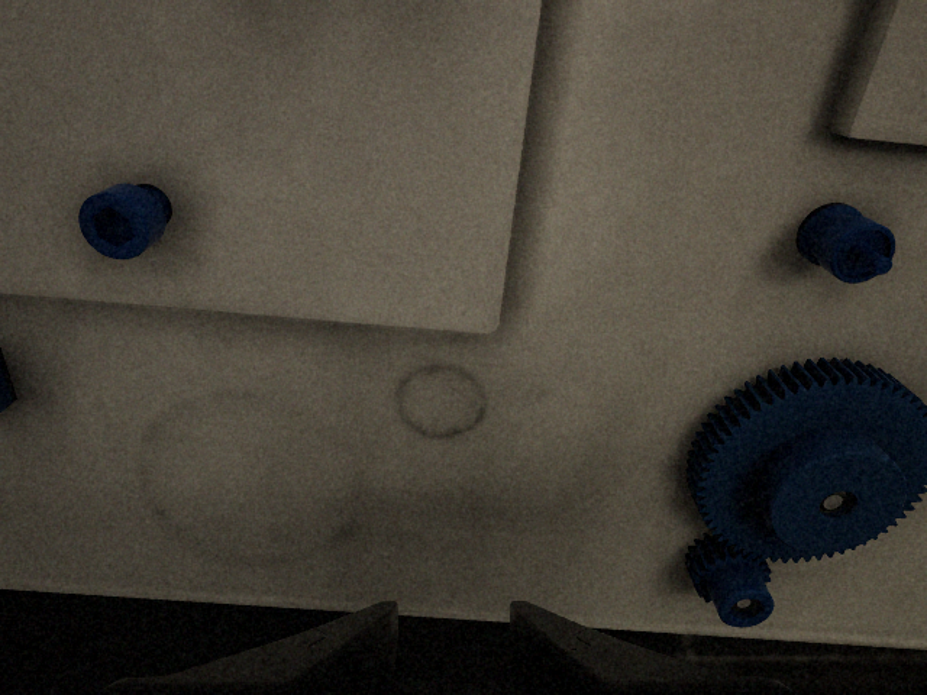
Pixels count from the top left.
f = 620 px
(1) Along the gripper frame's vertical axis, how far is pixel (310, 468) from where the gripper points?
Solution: Up: 30 mm.
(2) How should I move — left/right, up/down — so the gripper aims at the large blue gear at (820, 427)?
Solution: Right: 92 mm, then up: 46 mm.
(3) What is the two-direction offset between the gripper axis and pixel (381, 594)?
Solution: Left: 24 mm, then down: 17 mm.
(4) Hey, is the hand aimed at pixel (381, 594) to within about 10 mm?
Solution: No.
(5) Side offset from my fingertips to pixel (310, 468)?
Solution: Left: 41 mm.
